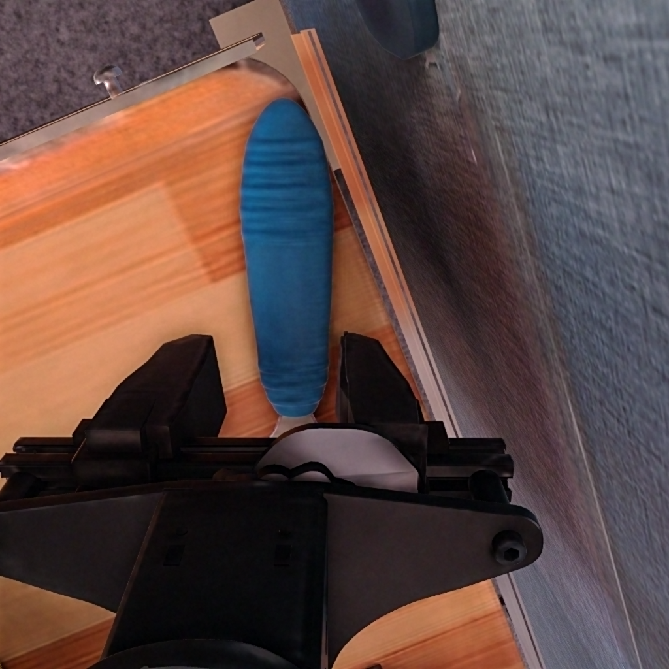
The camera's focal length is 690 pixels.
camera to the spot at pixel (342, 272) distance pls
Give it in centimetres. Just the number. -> 19.3
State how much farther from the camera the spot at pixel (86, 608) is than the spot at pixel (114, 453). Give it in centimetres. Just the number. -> 9.3
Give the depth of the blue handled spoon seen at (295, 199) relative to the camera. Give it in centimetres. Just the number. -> 16.8
